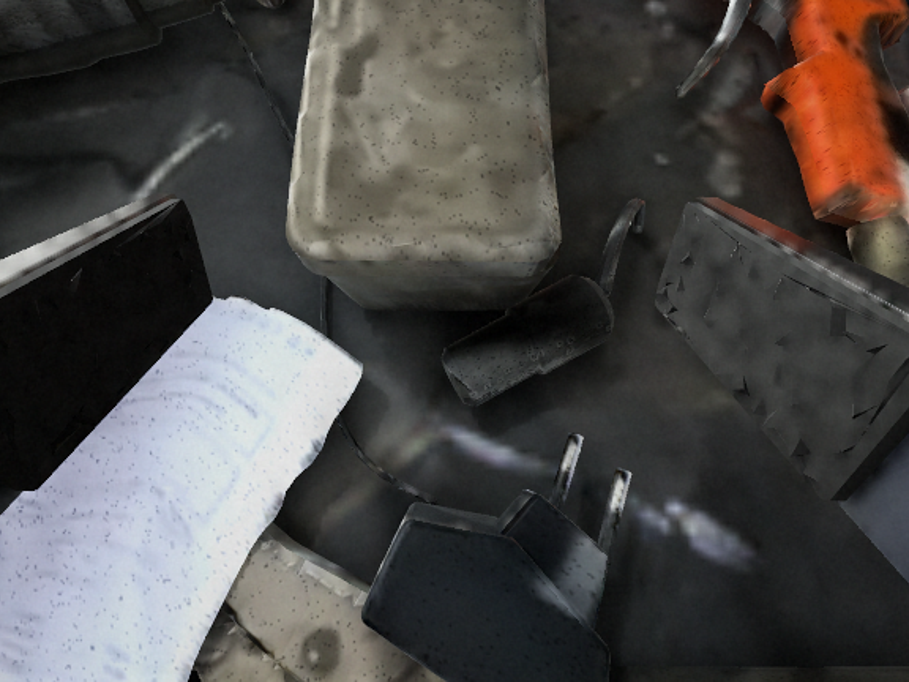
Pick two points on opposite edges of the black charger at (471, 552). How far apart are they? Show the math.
Actual size ≈ 5.6 cm
Edge pixels: (391, 544), (607, 567)
Size in the image = √((607 − 391)² + (567 − 544)²) = 217 px
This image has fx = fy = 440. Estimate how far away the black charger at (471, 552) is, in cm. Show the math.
Distance from the camera = focal length × actual size / size in the image = 440 × 5.6 / 217 = 11.4 cm
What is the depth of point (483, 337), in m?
0.141
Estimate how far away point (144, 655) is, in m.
0.125
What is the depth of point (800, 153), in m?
0.172
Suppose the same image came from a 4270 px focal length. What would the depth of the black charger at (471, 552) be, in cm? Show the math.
Distance from the camera = focal length × actual size / size in the image = 4270 × 5.6 / 217 = 110.2 cm
